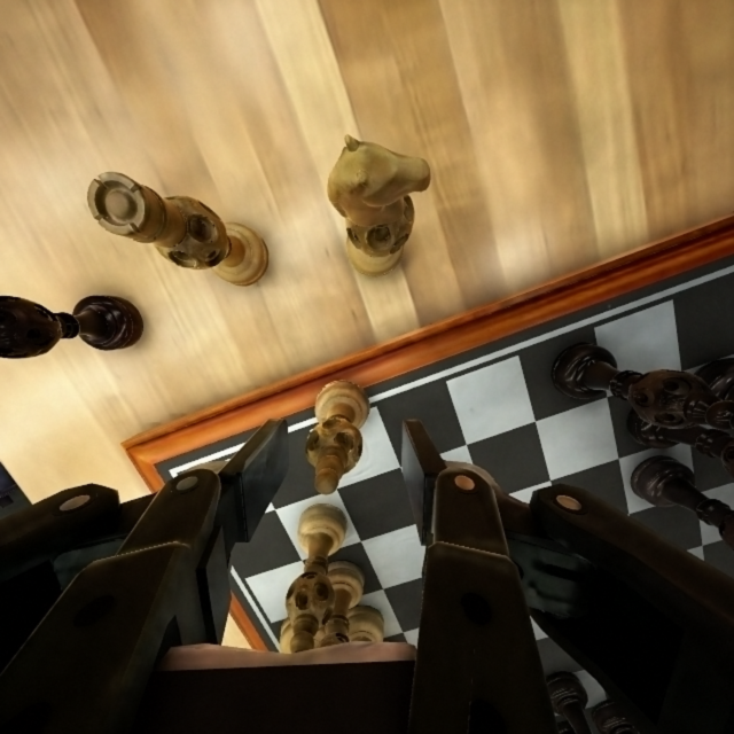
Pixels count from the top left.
The distance from the camera to the surface at (178, 327) exceeds that to the beige pawn at (314, 611) by forty-five millimetres.
The camera depth at the surface at (561, 338) is one hundred thirty-six millimetres.
From the viewpoint of this photo, the surface at (439, 256) is one hundred forty-five millimetres away.
The range from the camera to the surface at (616, 25) is one hundred twenty-four millimetres.
The distance between the camera and the surface at (703, 502) comes out to one hundred twenty-seven millimetres.
In this image, the depth of the surface at (428, 528) is roughly sixty-eight millimetres.
The camera depth at the surface at (52, 418) is one hundred sixty-five millimetres.
The straight-line distance between the beige pawn at (314, 611) and the surface at (561, 338) is one hundred sixty-nine millimetres.
